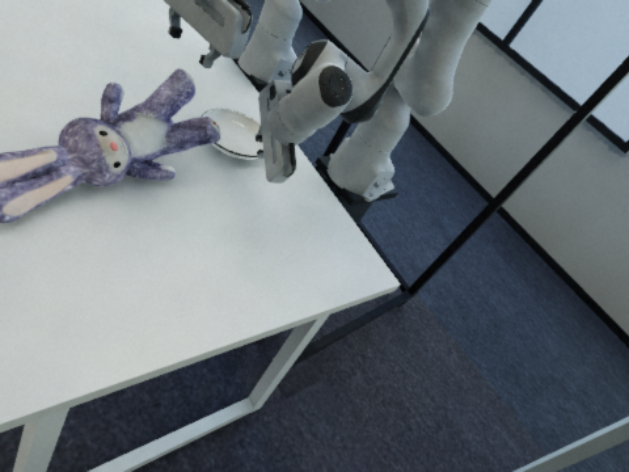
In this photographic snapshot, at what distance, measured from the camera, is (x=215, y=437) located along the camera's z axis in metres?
1.353

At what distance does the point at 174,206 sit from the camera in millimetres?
878

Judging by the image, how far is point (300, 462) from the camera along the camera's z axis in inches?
55.33

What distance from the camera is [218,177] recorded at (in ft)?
3.254

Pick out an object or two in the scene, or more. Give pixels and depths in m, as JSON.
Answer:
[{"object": "purple bunny doll", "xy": [134, 137], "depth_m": 0.827}]

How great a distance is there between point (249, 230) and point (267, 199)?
0.120 metres

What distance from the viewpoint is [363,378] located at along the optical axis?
172.8cm

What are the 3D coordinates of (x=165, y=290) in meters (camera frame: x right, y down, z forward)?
(-0.245, 0.090, 0.743)

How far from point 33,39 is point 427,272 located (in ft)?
5.158

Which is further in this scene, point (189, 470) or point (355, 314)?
point (355, 314)

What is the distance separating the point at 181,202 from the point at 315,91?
0.356 metres

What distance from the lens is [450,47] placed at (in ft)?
2.940

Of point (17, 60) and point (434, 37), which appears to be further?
point (17, 60)

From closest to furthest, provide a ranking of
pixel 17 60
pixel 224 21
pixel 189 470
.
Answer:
pixel 224 21 < pixel 17 60 < pixel 189 470

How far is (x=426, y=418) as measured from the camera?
5.651 ft

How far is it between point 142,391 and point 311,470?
22.99 inches

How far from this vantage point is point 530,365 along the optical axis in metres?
2.236

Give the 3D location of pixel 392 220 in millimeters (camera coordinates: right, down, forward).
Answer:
(474, -91, 2594)
